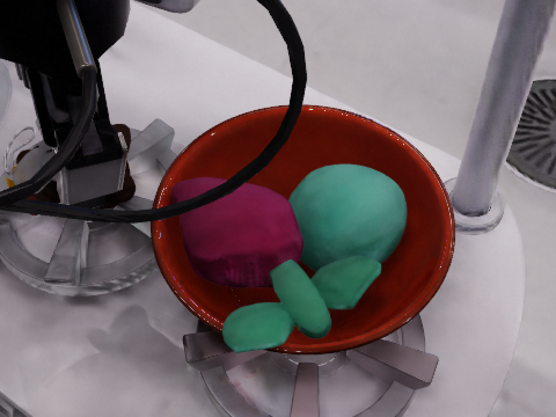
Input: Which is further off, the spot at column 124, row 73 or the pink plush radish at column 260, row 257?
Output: The more distant is the spot at column 124, row 73.
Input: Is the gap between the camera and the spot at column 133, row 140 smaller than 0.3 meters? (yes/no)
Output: No
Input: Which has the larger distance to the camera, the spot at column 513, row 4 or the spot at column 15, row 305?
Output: The spot at column 15, row 305, by depth.
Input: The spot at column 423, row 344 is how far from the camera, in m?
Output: Roughly 0.424 meters.
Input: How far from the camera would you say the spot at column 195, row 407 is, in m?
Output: Somewhere near 0.412 meters.
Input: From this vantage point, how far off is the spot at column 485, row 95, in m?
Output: Close to 0.410 meters.
